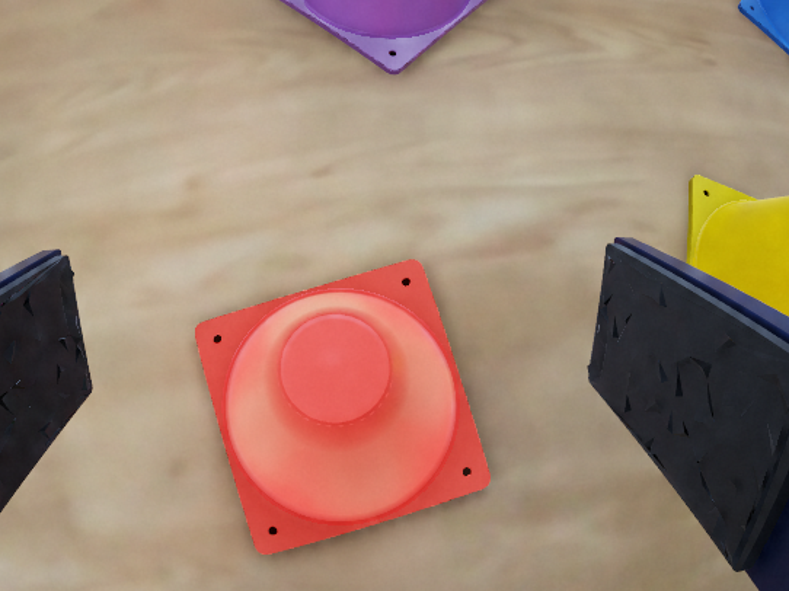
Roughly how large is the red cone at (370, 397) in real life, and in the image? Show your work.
True size ≈ 12.8 cm
Edge pixels: (222, 442), (458, 371)
Apparent size = √((458 - 222)² + (442 - 371)²) = 246 px
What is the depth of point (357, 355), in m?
0.128
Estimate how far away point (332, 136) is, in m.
0.324
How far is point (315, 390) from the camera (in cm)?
12.7
